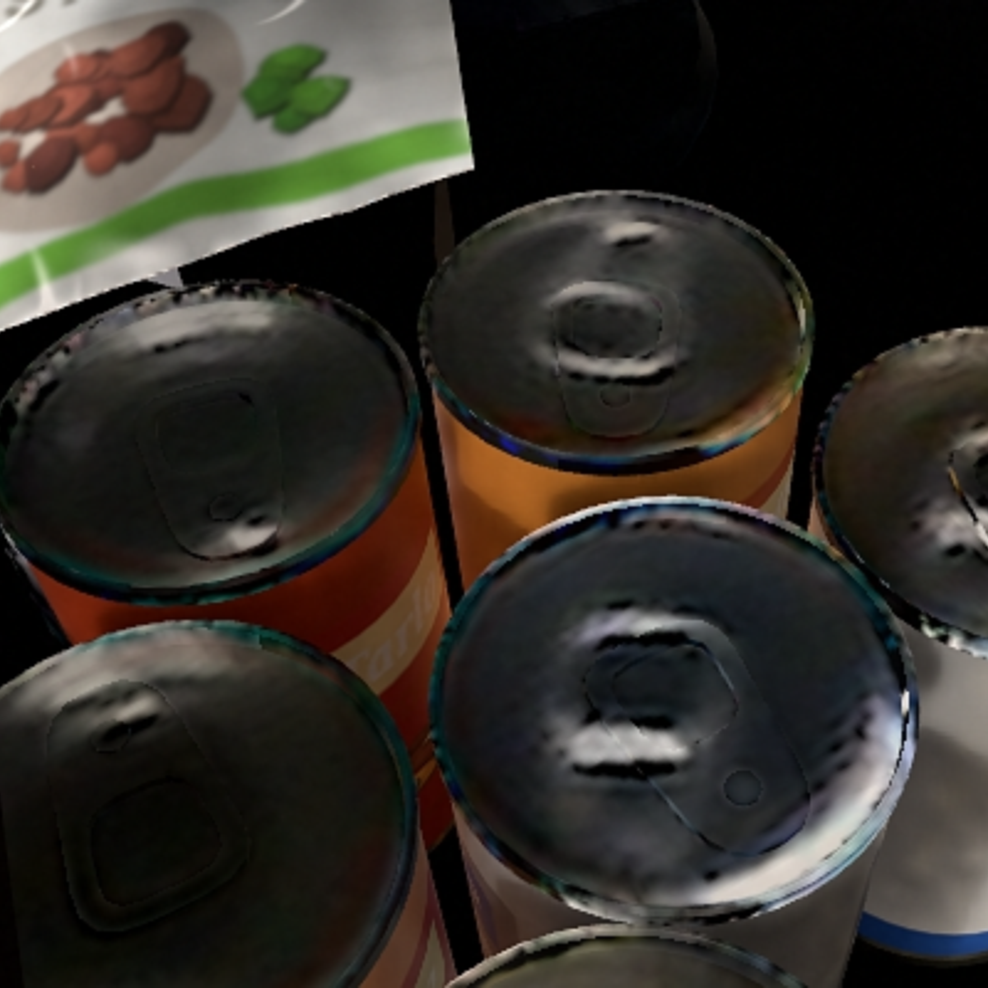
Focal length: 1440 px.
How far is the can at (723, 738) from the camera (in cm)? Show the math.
Physical size ~ 5.2 cm
Edges: (429, 714), (913, 755)
Apparent size = sqrt((913 - 429)**2 + (755 - 714)**2) = 486 px
Distance from the camera = focal length * physical size / apparent size = 1440 * 5.2 / 486 = 15.4 cm
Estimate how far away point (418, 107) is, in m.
0.222
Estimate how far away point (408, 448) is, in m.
0.178
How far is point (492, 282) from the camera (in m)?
0.201
